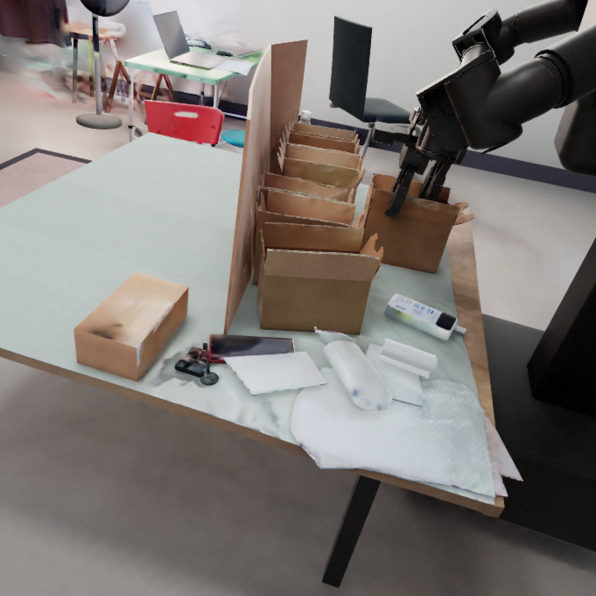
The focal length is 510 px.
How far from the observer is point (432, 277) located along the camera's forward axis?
1319 millimetres

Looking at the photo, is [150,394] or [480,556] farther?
[480,556]

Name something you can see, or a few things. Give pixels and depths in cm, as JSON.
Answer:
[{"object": "dark rectangular slab", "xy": [283, 346], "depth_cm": 97.8}, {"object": "brown cardboard carton", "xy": [124, 325], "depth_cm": 85.1}]

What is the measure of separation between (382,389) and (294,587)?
56.2cm

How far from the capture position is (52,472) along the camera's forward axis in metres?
1.277

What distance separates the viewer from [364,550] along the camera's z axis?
1.248m

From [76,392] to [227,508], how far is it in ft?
1.903

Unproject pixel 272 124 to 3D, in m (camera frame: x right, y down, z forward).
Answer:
(-0.077, -0.525, 1.539)

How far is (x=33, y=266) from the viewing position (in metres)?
1.076

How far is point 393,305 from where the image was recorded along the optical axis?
1125mm

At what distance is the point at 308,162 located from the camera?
1335 mm

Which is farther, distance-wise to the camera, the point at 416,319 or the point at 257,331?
the point at 416,319

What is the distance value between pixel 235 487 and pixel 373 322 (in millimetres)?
586

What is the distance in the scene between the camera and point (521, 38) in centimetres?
130.6

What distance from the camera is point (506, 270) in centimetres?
261.5

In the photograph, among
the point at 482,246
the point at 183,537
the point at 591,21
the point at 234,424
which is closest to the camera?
the point at 234,424

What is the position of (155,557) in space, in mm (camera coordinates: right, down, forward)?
(-319, 580, 1148)

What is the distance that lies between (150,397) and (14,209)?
0.736m
